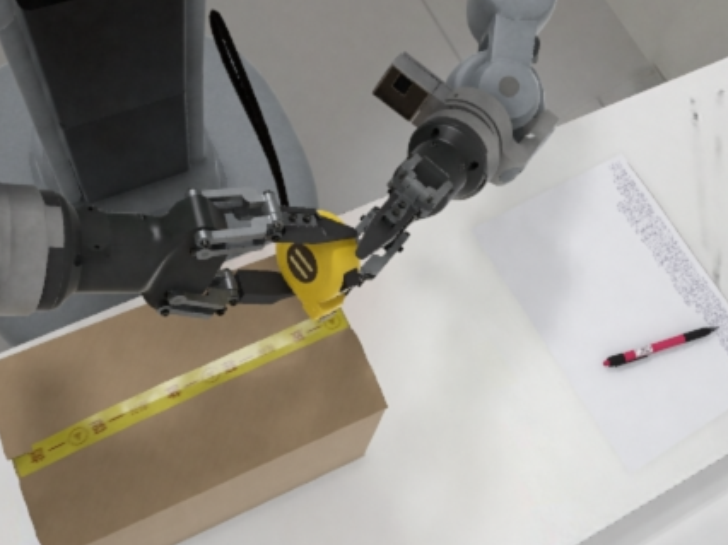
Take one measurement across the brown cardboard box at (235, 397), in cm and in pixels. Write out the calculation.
Real size ~ 26.3 cm
Endpoints: (18, 482), (363, 348)
Size in pixels = sqrt((363 - 18)**2 + (482 - 348)**2) = 370 px
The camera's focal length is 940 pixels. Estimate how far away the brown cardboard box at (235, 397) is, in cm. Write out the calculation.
Distance = focal length * real size / size in pixels = 940 * 26.3 / 370 = 66.8 cm
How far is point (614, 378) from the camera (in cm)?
97.2
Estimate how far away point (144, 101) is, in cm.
113.7
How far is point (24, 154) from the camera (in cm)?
144.1
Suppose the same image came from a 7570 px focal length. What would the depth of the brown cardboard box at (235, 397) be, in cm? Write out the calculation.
Distance = focal length * real size / size in pixels = 7570 * 26.3 / 370 = 538.1 cm
